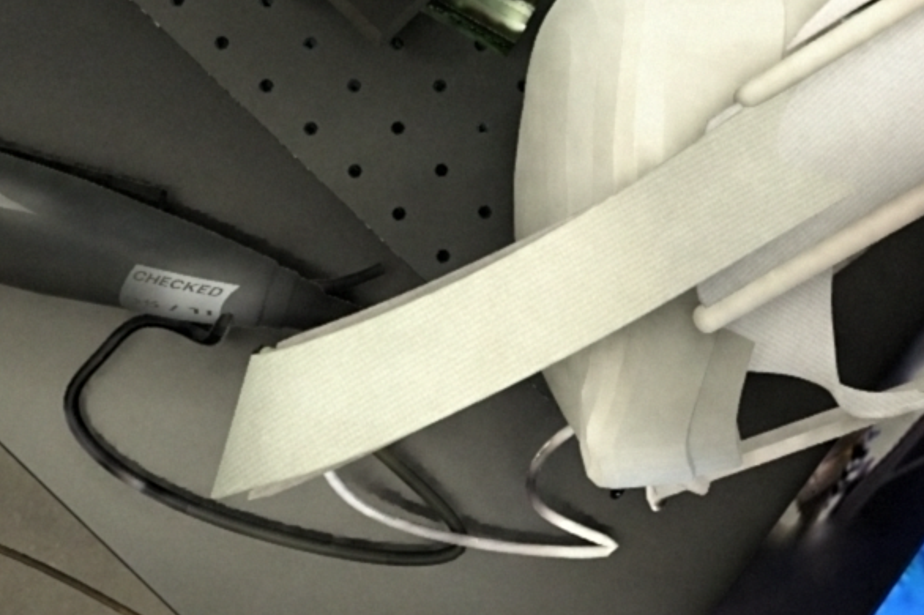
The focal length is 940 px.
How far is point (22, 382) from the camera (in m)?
0.375
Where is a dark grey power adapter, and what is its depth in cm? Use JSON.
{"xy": [62, 215], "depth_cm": 34.3}
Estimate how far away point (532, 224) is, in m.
0.351
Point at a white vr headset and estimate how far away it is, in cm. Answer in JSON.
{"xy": [655, 172], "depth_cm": 29.6}
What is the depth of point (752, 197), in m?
0.303
